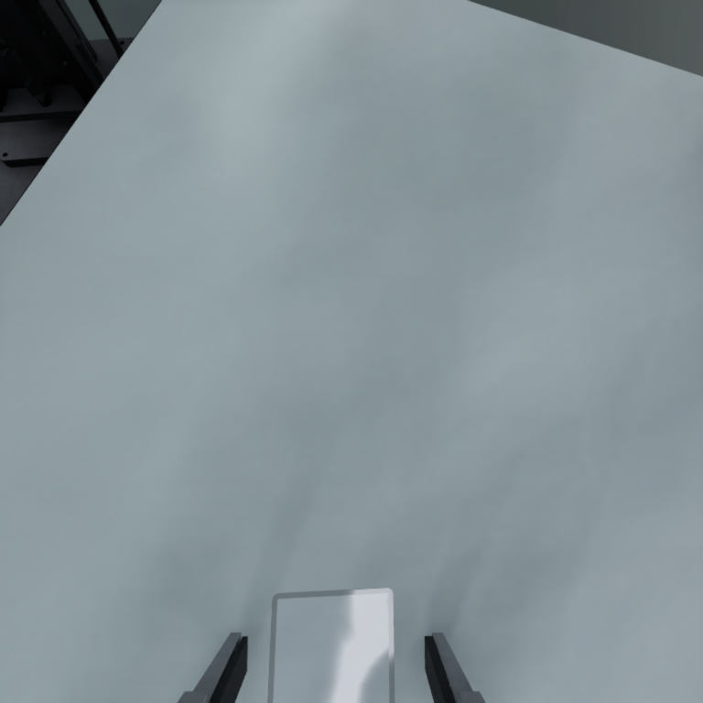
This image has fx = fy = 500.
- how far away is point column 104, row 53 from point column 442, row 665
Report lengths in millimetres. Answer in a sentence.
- The distance from point column 442, row 665 to point column 104, row 53 is 843 mm.
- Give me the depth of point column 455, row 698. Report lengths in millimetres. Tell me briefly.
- The depth of point column 455, row 698 is 148 mm.
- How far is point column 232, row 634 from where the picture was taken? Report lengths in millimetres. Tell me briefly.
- The depth at point column 232, row 634 is 188 mm.
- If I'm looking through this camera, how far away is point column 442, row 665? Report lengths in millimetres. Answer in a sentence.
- In camera coordinates, point column 442, row 665 has a depth of 167 mm.
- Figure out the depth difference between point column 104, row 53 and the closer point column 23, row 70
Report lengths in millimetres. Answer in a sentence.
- The camera's distance to point column 104, row 53 is greater than its distance to point column 23, row 70 by 121 mm.
